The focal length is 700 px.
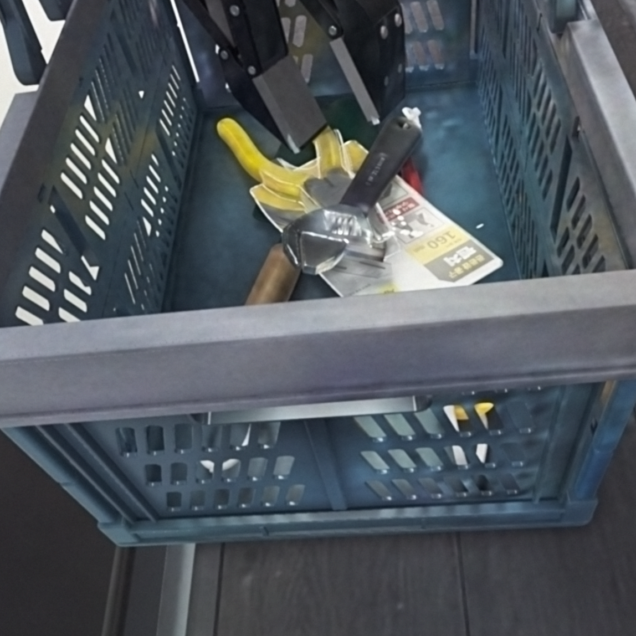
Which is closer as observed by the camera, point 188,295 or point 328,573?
point 328,573

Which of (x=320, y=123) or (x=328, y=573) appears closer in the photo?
(x=328, y=573)

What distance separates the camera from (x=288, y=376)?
18.3 cm

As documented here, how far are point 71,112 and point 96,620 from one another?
0.674 metres

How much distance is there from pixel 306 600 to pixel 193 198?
240mm

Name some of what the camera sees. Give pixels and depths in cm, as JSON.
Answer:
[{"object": "adjustable wrench", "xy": [333, 231], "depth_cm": 32.1}]

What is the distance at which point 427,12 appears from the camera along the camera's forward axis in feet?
1.327

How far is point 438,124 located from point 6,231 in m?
0.285

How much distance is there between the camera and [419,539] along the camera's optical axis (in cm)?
28.3

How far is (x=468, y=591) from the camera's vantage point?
10.59 inches

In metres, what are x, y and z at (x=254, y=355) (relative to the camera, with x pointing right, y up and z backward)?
(-0.016, -0.009, -0.176)

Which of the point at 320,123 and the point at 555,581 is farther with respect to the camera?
the point at 320,123

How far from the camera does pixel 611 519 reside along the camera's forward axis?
0.910ft

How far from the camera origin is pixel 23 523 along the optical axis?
2.845 feet

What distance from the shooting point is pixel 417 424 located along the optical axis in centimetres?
22.4

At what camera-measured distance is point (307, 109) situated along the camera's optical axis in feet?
1.088

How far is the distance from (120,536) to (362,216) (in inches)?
6.87

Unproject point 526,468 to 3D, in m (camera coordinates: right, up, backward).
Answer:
(0.075, -0.054, -0.250)
